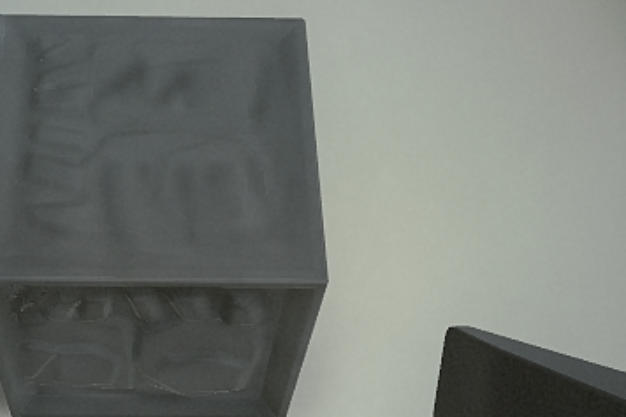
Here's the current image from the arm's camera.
Q1. What is the two-direction offset between the gripper axis and the dark grey block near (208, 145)?
A1. 1.3 centimeters to the right and 1.2 centimeters up

Q2. How far forward must the end effector still travel before its fingertips draw even with the dark grey block?
(A) 7.0 centimeters
(B) 4.9 centimeters
A2. (B) 4.9 centimeters

